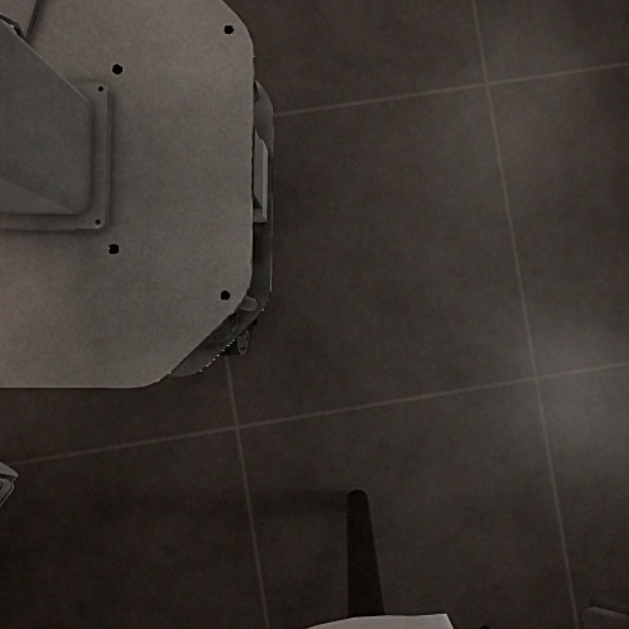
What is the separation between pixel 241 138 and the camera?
0.659m

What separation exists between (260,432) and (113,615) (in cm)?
45.0

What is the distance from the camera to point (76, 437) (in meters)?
1.069

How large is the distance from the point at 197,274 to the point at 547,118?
804 mm

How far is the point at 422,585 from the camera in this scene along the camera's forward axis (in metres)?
1.017

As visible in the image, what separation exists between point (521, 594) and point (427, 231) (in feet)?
2.429

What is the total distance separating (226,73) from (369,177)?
45.1 cm

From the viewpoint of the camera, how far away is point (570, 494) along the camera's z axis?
1007 millimetres

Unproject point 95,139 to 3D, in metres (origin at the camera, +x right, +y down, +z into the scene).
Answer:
(-0.256, -0.207, 0.656)

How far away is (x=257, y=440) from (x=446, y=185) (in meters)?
0.631

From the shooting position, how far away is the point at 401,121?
1059 mm

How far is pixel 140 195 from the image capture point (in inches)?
26.09

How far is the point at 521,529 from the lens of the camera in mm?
1010

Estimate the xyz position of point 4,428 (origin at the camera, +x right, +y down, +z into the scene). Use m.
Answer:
(-0.595, 0.222, 1.078)

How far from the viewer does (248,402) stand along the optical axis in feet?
3.454

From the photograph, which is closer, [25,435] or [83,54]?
[83,54]

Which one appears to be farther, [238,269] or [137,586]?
[137,586]

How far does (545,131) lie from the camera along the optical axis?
41.00 inches

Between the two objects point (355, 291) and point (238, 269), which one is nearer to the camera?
point (238, 269)

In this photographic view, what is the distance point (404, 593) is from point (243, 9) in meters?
1.201

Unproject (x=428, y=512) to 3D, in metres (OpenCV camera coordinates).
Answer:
(0.228, 0.390, 1.023)
